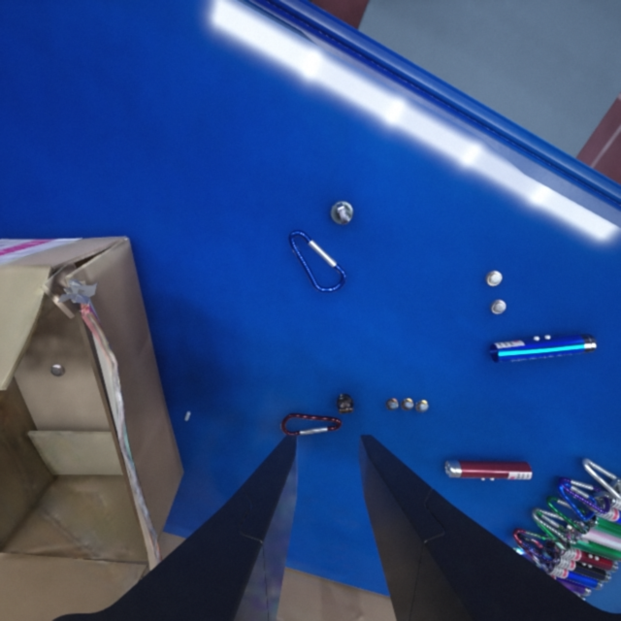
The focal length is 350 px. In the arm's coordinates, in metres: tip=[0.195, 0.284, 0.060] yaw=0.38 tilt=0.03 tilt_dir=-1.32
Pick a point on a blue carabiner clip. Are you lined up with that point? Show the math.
Blue carabiner clip: at (301, 258)
Going straight down, the gripper lands at: (320, 310)
Offset right in the picture ≈ -0.012 m
Offset up in the picture ≈ 0.035 m
Picture right, in the arm's axes = (cos(yaw), sin(yaw)) = (cos(0.38), sin(0.38)) = (0.929, 0.371)
Picture up, in the arm's axes = (-sin(yaw), cos(yaw)) = (-0.371, 0.929)
Move = offset right × picture right + offset up × picture up = -0.012 × (0.929, 0.371) + 0.035 × (-0.371, 0.929) = (-0.024, 0.028) m
Goal = tip + move = (0.195, 0.284) + (-0.024, 0.028) = (0.171, 0.312) m
Length of the move = √((-0.024)² + 0.028²) = 0.037 m
Lined up (within 0.02 m)? 0.037 ≥ 0.02, so no
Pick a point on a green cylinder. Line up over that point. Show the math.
Green cylinder: at (604, 523)
Going straight down, the gripper lands at: (320, 310)
Offset right in the picture ≈ 0.241 m
Offset up in the picture ≈ -0.191 m
Picture right, in the arm's axes = (cos(yaw), sin(yaw)) = (cos(0.38), sin(0.38)) = (0.929, 0.371)
Picture up, in the arm's axes = (-sin(yaw), cos(yaw)) = (-0.371, 0.929)
Move = offset right × picture right + offset up × picture up = 0.241 × (0.929, 0.371) + (-0.191) × (-0.371, 0.929) = (0.295, -0.088) m
Goal = tip + move = (0.195, 0.284) + (0.295, -0.088) = (0.490, 0.196) m
Length of the move = √(0.295² + (-0.088)²) = 0.308 m
Already lined up (within 0.02 m)? 0.308 ≥ 0.02, so no
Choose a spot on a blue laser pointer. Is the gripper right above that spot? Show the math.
Blue laser pointer: at (555, 347)
Going straight down, the gripper lands at: (320, 310)
Offset right in the picture ≈ 0.150 m
Offset up in the picture ≈ -0.021 m
Picture right, in the arm's axes = (cos(yaw), sin(yaw)) = (cos(0.38), sin(0.38)) = (0.929, 0.371)
Picture up, in the arm's axes = (-sin(yaw), cos(yaw)) = (-0.371, 0.929)
Move = offset right × picture right + offset up × picture up = 0.150 × (0.929, 0.371) + (-0.021) × (-0.371, 0.929) = (0.147, 0.036) m
Goal = tip + move = (0.195, 0.284) + (0.147, 0.036) = (0.342, 0.320) m
Length of the move = √(0.147² + 0.036²) = 0.151 m
Lined up (within 0.02 m)? 0.151 ≥ 0.02, so no
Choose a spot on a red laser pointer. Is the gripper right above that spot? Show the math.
Red laser pointer: at (471, 467)
Going straight down, the gripper lands at: (320, 310)
Offset right in the picture ≈ 0.117 m
Offset up in the picture ≈ -0.128 m
Picture right, in the arm's axes = (cos(yaw), sin(yaw)) = (cos(0.38), sin(0.38)) = (0.929, 0.371)
Picture up, in the arm's axes = (-sin(yaw), cos(yaw)) = (-0.371, 0.929)
Move = offset right × picture right + offset up × picture up = 0.117 × (0.929, 0.371) + (-0.128) × (-0.371, 0.929) = (0.156, -0.076) m
Goal = tip + move = (0.195, 0.284) + (0.156, -0.076) = (0.351, 0.208) m
Length of the move = √(0.156² + (-0.076)²) = 0.174 m
Lined up (within 0.02 m)? 0.174 ≥ 0.02, so no
